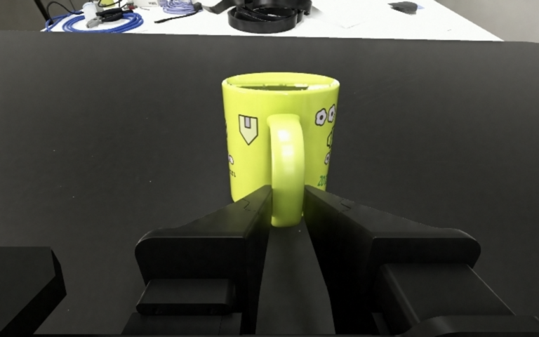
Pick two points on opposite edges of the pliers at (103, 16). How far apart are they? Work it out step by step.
Actual size ≈ 10.5 cm
Edges: (87, 22), (123, 11)
Size in pixels = √((123 − 87)² + (22 − 11)²) = 38 px
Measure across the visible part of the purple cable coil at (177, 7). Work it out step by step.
Actual size ≈ 9.7 cm
Edges: (162, 7), (193, 7)
Size in pixels = 193 − 162 = 31 px
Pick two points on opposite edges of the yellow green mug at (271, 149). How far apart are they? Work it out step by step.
Actual size ≈ 7.6 cm
Edges: (227, 149), (331, 149)
Size in pixels = 331 − 227 = 104 px
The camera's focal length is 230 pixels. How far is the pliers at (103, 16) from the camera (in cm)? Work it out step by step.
Depth = focal length × actual size / size in pixels = 230 × 10.5 / 38 = 63.6 cm
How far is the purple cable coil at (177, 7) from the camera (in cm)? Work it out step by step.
Depth = focal length × actual size / size in pixels = 230 × 9.7 / 31 = 72.0 cm
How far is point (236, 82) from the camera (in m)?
0.17
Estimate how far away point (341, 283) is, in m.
0.08
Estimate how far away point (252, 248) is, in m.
0.07
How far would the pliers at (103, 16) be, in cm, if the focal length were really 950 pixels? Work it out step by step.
Depth = focal length × actual size / size in pixels = 950 × 10.5 / 38 = 262.5 cm
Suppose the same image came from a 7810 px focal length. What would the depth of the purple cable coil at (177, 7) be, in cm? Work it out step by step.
Depth = focal length × actual size / size in pixels = 7810 × 9.7 / 31 = 2443.8 cm
